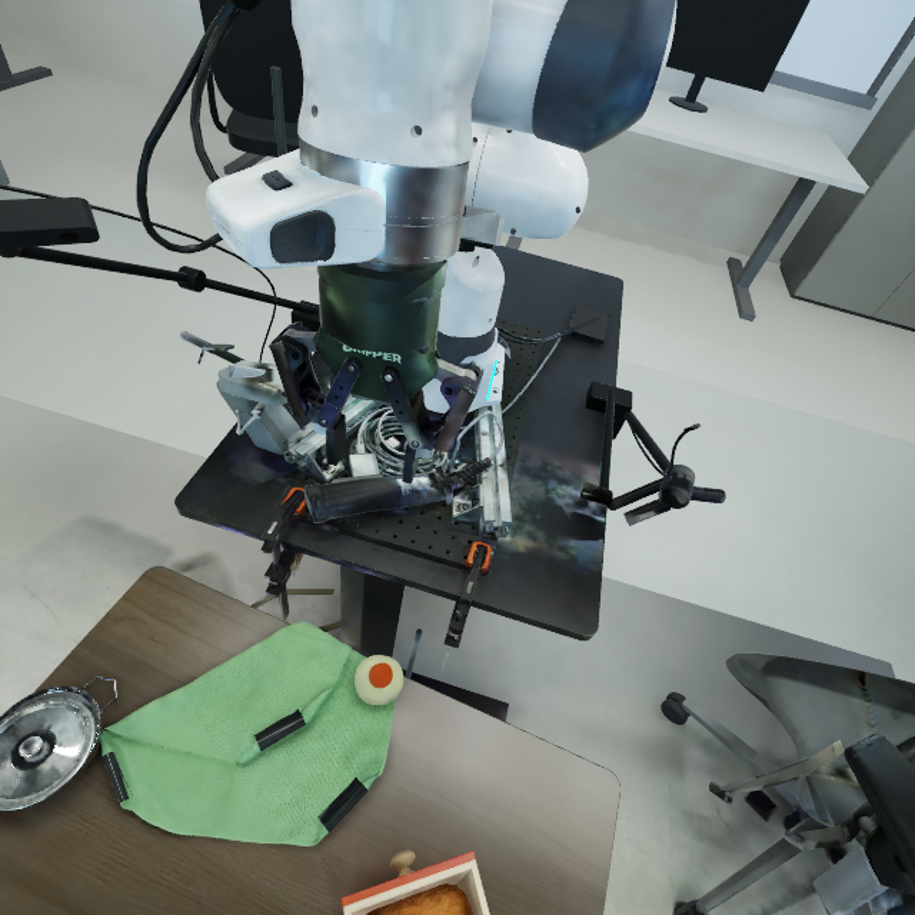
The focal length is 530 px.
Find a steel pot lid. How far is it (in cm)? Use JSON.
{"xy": [39, 768], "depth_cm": 49.6}
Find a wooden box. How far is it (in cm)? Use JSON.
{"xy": [372, 897], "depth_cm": 43.0}
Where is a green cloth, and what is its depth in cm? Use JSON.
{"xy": [218, 759], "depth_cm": 55.0}
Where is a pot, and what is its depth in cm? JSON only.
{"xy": [67, 691], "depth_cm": 54.6}
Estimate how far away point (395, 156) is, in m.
0.238
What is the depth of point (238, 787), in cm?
53.5
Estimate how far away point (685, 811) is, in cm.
123.5
